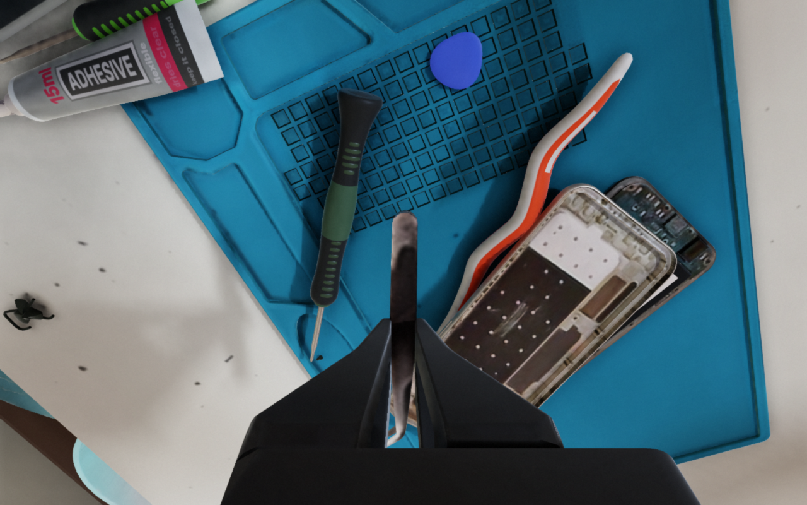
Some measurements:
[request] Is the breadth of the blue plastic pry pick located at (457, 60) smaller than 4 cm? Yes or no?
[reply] yes
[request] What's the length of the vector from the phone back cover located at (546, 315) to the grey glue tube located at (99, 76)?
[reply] 21.2 cm
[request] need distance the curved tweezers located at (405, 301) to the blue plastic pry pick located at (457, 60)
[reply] 9.9 cm
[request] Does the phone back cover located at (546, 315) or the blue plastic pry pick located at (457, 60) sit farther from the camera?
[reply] the phone back cover
